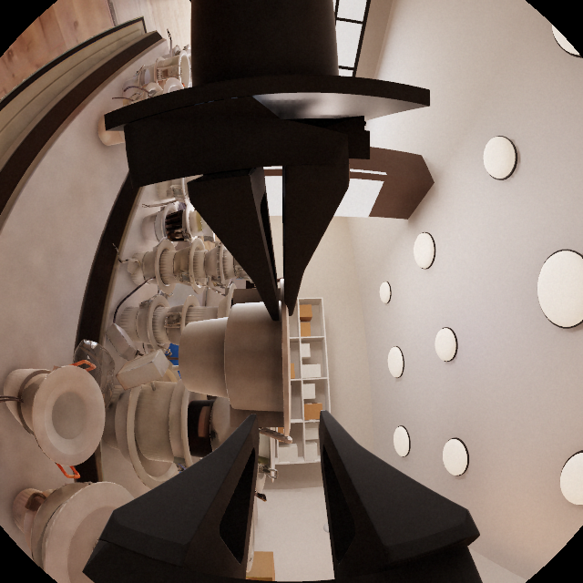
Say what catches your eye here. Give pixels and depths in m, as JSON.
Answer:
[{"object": "white small ring downlight", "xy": [32, 398], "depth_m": 0.120}]

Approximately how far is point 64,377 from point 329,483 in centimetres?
21.1

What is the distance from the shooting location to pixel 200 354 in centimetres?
12.8

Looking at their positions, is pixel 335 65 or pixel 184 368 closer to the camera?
pixel 335 65

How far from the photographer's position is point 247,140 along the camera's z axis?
0.065 meters

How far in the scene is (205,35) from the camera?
0.164ft

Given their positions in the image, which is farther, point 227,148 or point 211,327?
point 211,327

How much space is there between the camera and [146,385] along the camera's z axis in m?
0.303

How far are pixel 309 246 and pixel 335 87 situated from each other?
5.5 cm

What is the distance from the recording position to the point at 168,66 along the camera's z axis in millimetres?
268

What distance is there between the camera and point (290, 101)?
68mm

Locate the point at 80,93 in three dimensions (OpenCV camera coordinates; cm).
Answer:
(-32.4, -30.5, 21.3)

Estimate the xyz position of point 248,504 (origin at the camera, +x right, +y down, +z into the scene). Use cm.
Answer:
(-1.6, 7.8, 7.1)

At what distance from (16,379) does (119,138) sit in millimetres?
358

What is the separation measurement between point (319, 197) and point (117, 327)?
0.398 meters

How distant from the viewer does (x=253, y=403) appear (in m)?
0.123

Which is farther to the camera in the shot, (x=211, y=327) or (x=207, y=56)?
(x=211, y=327)

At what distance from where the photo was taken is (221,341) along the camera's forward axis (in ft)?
0.429
